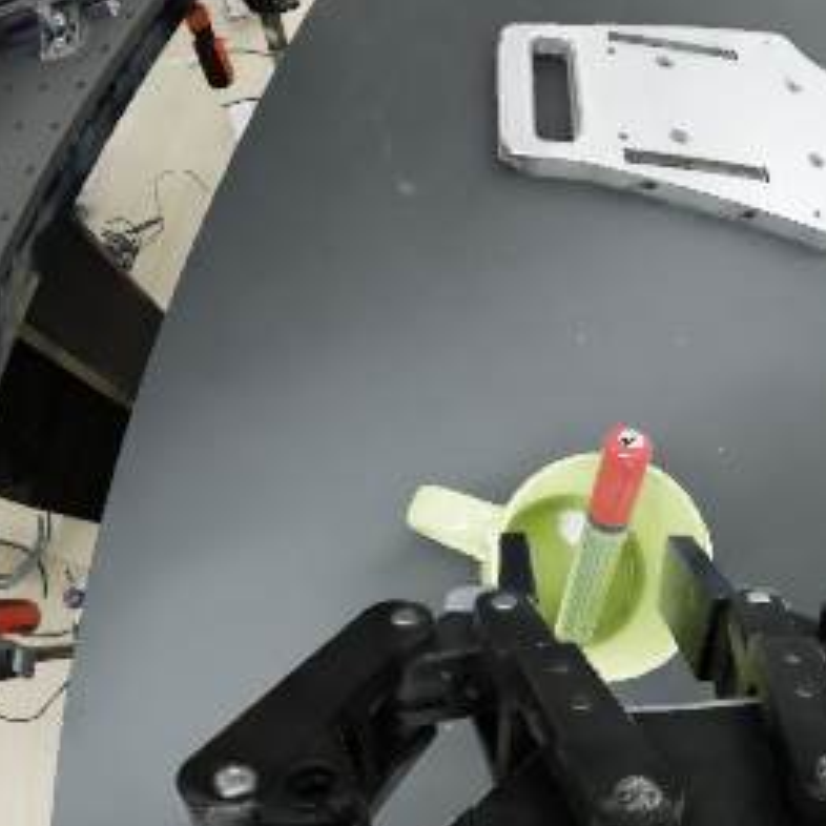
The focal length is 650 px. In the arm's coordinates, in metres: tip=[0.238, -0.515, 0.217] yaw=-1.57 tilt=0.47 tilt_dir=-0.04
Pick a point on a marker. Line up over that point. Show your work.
Marker: at (597, 550)
Where the gripper would land: (526, 579)
Gap right in the picture ≈ 0.020 m
Gap up in the picture ≈ 0.010 m
Picture right, in the arm's axes = (cos(yaw), sin(yaw)) = (cos(-1.57), sin(-1.57)) = (0.001, -1.000)
Picture up, in the arm's axes = (-sin(yaw), cos(yaw)) = (1.000, 0.001)
Move = gap right · picture right + gap up · picture up = 0.020 · (0.001, -1.000) + 0.010 · (1.000, 0.001) = (0.010, -0.020) m
New position = tip + move = (0.238, -0.515) + (0.010, -0.020) = (0.248, -0.535) m
Distance to move = √(0.010² + (-0.020)²) = 0.022 m
Lined up before the move (within 0.02 m)? 0.022 ≥ 0.02, so no
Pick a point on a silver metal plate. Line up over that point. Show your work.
Silver metal plate: at (767, 118)
Where the gripper would land: (526, 579)
Gap right in the picture ≈ 0.168 m
Gap up in the picture ≈ 0.299 m
Picture right, in the arm's axes = (cos(yaw), sin(yaw)) = (cos(-1.57), sin(-1.57)) = (0.001, -1.000)
Picture up, in the arm's axes = (-sin(yaw), cos(yaw)) = (1.000, 0.001)
Move = gap right · picture right + gap up · picture up = 0.168 · (0.001, -1.000) + 0.299 · (1.000, 0.001) = (0.299, -0.168) m
New position = tip + move = (0.238, -0.515) + (0.299, -0.168) = (0.537, -0.683) m
Distance to move = √(0.299² + (-0.168)²) = 0.343 m
Lined up before the move (within 0.02 m)? 0.343 ≥ 0.02, so no
